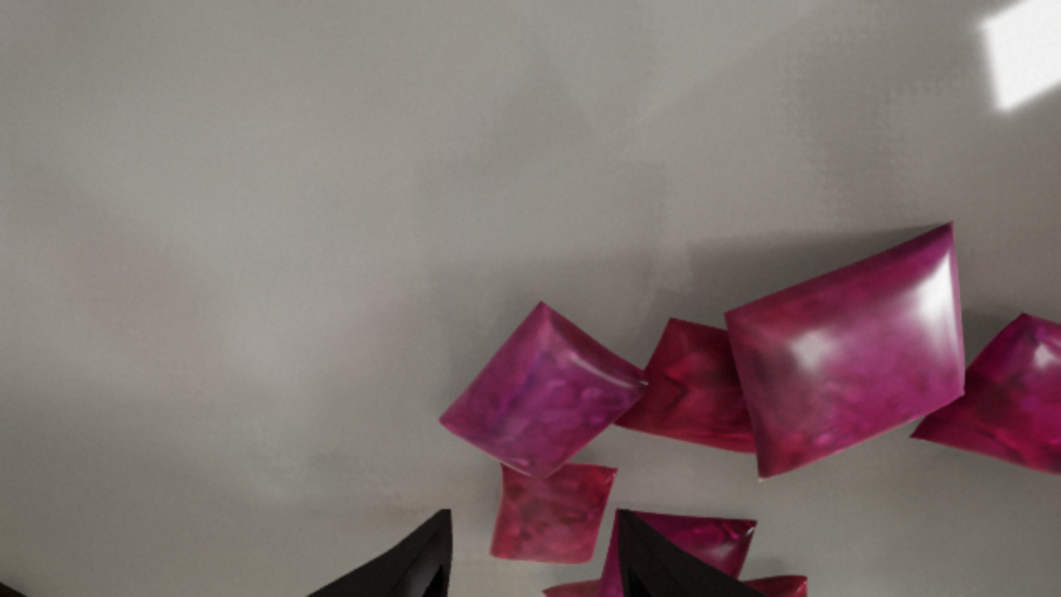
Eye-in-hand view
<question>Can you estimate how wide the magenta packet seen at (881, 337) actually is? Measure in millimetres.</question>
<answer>about 51 mm</answer>
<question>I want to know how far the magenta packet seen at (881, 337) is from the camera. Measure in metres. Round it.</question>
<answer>about 0.11 m</answer>
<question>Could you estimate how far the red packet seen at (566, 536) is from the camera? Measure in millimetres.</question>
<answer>about 152 mm</answer>
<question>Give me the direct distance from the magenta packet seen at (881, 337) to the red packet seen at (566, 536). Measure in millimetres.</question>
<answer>about 99 mm</answer>
